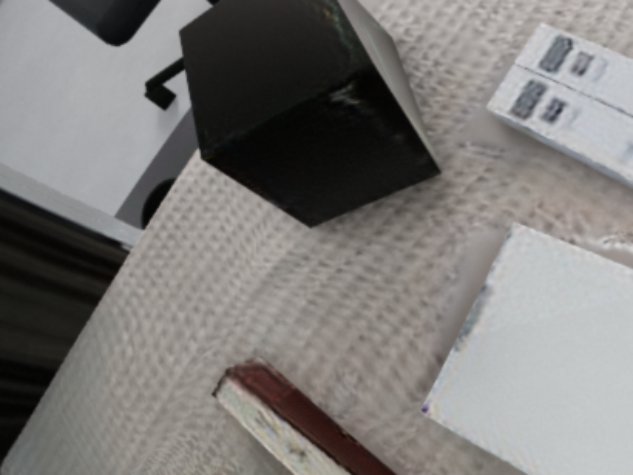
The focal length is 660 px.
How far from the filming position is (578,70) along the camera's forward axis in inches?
12.11

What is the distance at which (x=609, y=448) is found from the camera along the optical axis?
0.22 meters

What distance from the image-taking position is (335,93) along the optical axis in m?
0.27

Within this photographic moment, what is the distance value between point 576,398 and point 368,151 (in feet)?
0.49

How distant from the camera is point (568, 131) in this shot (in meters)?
0.30

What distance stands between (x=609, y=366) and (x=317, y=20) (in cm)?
19.3

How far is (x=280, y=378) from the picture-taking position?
13.81 inches

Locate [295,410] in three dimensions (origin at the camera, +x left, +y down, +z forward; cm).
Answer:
(1.1, 8.8, 32.8)

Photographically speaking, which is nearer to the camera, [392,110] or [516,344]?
[516,344]

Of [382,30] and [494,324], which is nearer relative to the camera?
[494,324]

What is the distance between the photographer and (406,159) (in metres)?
0.33

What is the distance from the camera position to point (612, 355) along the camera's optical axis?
9.27 inches

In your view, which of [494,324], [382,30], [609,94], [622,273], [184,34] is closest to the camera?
[622,273]

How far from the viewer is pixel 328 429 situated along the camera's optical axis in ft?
1.05

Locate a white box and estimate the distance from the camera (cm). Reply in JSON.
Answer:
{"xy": [602, 346], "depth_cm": 23.9}

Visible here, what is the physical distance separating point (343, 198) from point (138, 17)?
84.7 centimetres

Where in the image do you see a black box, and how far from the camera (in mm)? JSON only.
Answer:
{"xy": [283, 84], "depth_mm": 281}

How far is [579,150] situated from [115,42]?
945 millimetres

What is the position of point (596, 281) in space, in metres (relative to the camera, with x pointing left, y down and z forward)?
(-0.113, 0.018, 0.249)
